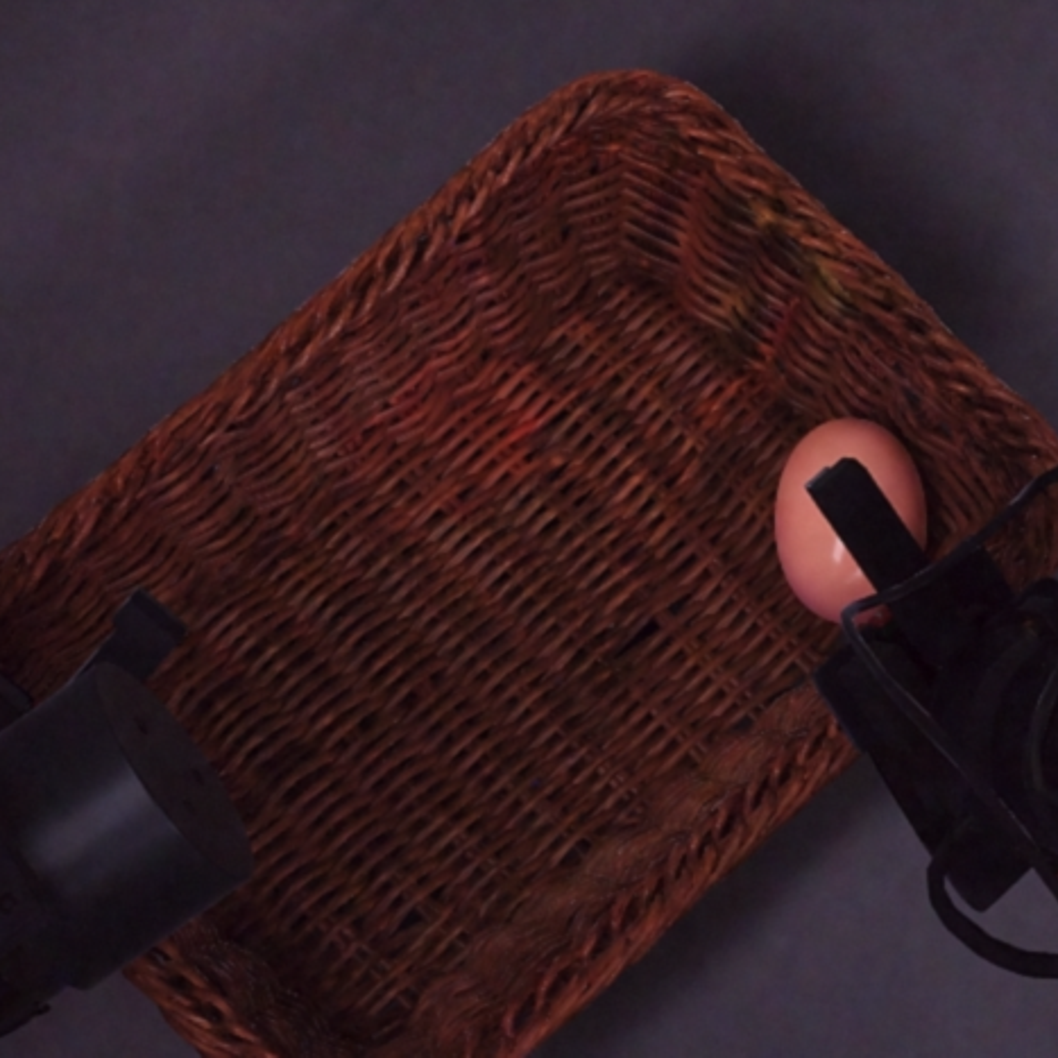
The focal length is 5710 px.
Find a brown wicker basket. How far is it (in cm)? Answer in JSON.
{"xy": [214, 567], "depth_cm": 159.1}
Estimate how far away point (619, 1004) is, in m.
1.593
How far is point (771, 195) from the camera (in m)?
1.594
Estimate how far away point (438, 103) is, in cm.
168.5
